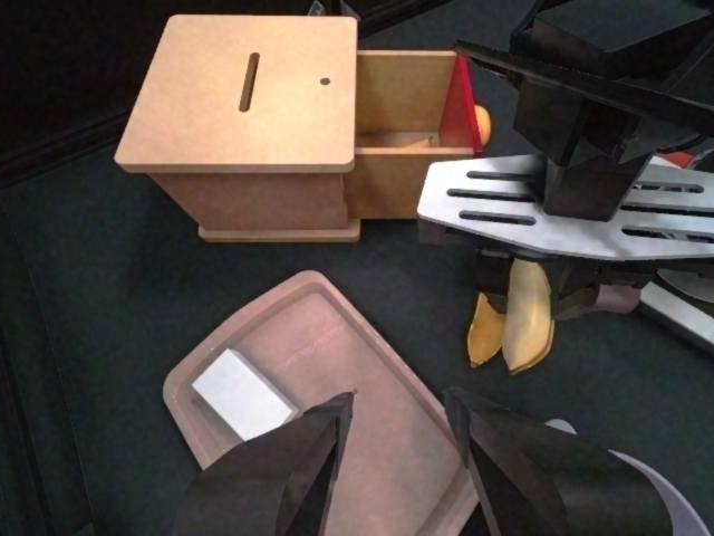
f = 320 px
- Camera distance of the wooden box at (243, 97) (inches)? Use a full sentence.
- Looking through the camera, the wooden box at (243, 97) is about 9.1 in away.
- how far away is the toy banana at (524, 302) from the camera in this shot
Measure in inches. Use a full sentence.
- Looking through the camera, the toy banana at (524, 302) is about 8.4 in away.
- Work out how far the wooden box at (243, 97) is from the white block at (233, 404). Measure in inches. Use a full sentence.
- A string stretched from the wooden box at (243, 97) to the white block at (233, 404) would measure 8.5 in.
